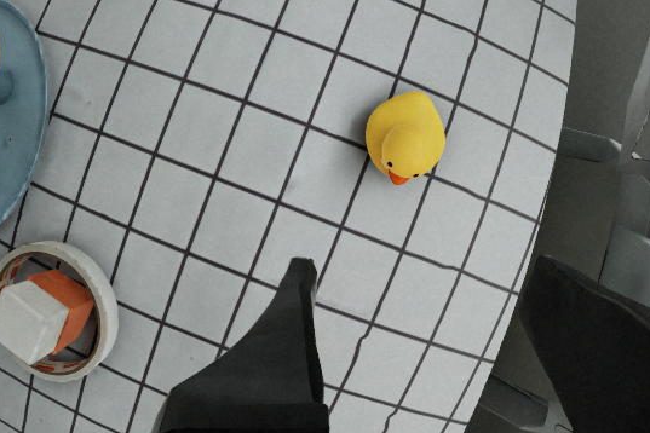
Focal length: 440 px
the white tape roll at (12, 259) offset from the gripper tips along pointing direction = 9.7 cm
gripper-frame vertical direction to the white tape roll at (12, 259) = Down
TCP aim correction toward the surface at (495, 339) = Right by 9.0 cm, down by 11.2 cm
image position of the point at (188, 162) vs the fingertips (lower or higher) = Higher
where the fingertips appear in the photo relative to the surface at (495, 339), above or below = Above
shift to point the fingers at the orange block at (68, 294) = Left by 17.0 cm, down by 7.3 cm
